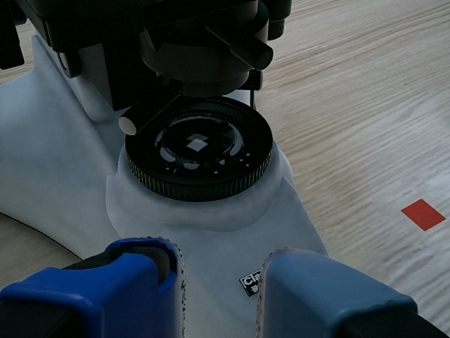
Question: Which side would I find pixel (183, 177) on relative to my fingers, left or right? Use a full sentence.
Answer: Relative to the gripper, pixel (183, 177) is on the left.

Question: Which side would I find pixel (8, 124) on relative to my fingers, left or right? Use a full sentence.
Answer: Relative to the gripper, pixel (8, 124) is on the left.

Question: Which side would I find pixel (71, 56) on relative to my fingers, left or right? Use a full sentence.
Answer: Relative to the gripper, pixel (71, 56) is on the left.

Question: How much more must the gripper move forward for its fingers to be level with pixel (8, 124)? Measure in inches. Roughly is fine. Use a full sentence.
Answer: The approach depth from the fingertips to pixel (8, 124) is about 8 inches.

Question: What is the depth gap between the gripper fingertips and pixel (71, 56), along the approach direction only? Measure in inches. Roughly is fine. Use a full sentence.
Answer: The forward offset of pixel (71, 56) from the gripper's fingertips along the gripper's axis is 7 inches.

